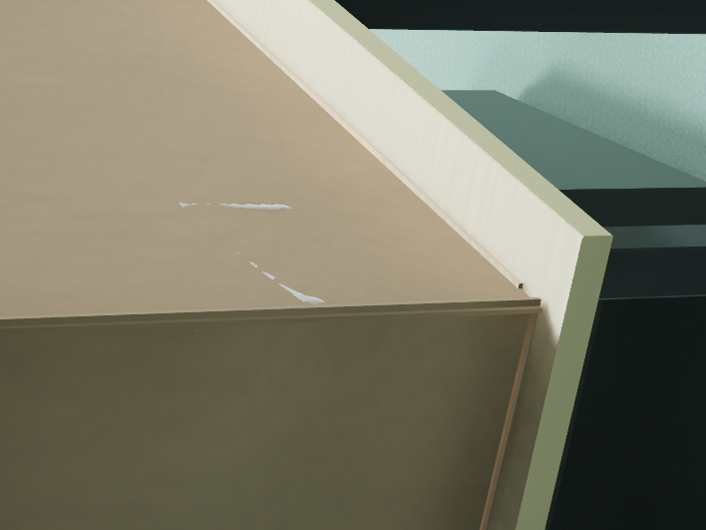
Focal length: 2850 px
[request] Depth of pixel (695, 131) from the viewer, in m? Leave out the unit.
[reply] 3.11
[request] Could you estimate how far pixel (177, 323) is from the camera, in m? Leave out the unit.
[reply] 1.84
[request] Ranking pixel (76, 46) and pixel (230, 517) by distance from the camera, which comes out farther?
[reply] pixel (76, 46)
